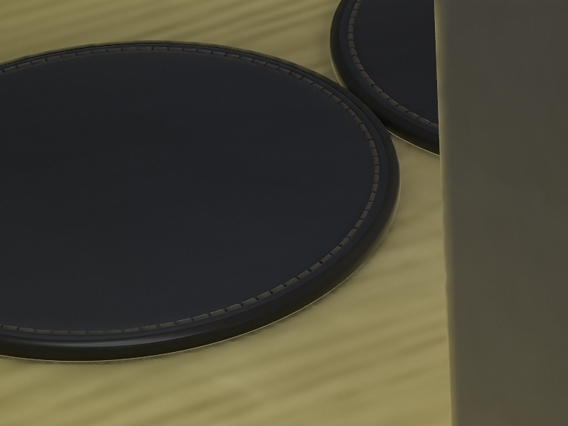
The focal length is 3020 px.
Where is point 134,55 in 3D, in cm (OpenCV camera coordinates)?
(-3.2, -3.4, 64.5)

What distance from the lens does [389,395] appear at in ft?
1.786

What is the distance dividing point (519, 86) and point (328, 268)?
11.86 inches

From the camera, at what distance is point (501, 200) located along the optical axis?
0.284 meters

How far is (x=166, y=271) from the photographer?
1.885 ft

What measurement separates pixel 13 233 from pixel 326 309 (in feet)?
0.215

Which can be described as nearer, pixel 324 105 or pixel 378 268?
pixel 378 268

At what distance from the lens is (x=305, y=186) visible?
596 mm

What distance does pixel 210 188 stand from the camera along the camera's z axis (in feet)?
1.960

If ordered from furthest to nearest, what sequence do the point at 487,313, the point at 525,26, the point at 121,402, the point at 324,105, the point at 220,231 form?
the point at 324,105, the point at 220,231, the point at 121,402, the point at 487,313, the point at 525,26

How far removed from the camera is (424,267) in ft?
1.897

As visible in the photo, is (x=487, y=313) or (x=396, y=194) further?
(x=396, y=194)

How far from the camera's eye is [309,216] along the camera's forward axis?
588 millimetres

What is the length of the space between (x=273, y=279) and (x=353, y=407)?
0.039m

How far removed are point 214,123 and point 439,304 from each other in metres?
0.076

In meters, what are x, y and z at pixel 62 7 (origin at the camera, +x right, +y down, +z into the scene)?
(-0.049, -0.046, 0.673)

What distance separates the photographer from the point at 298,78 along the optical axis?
0.633 metres
